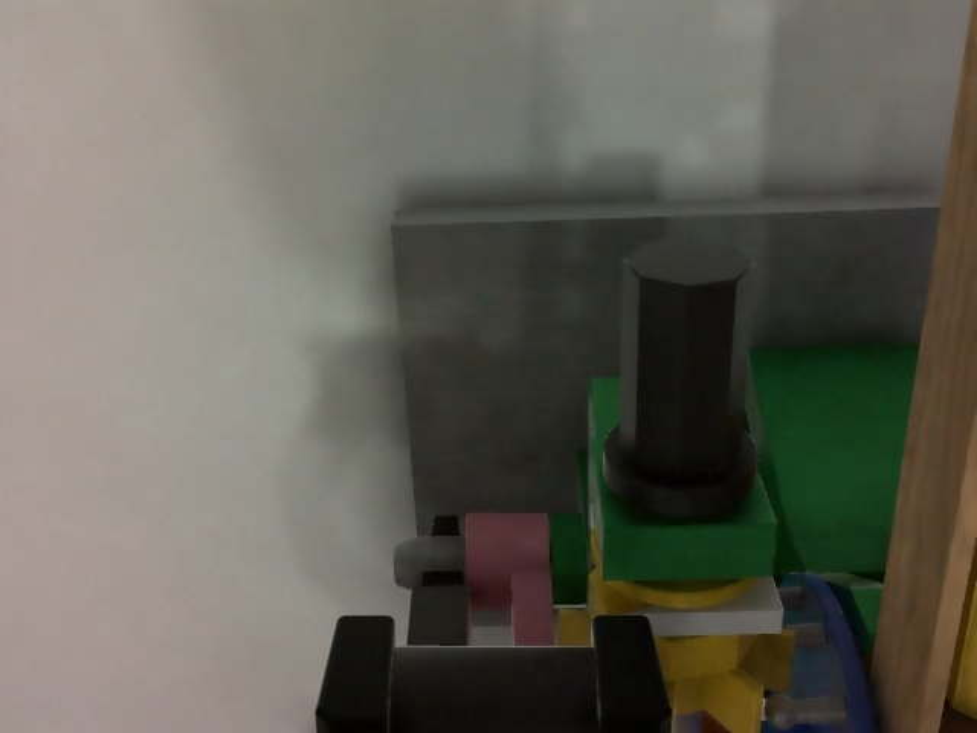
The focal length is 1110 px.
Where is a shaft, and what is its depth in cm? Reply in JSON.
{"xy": [655, 439], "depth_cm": 15.2}
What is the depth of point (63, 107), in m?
0.240
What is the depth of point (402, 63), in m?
0.235
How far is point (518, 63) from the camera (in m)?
0.235
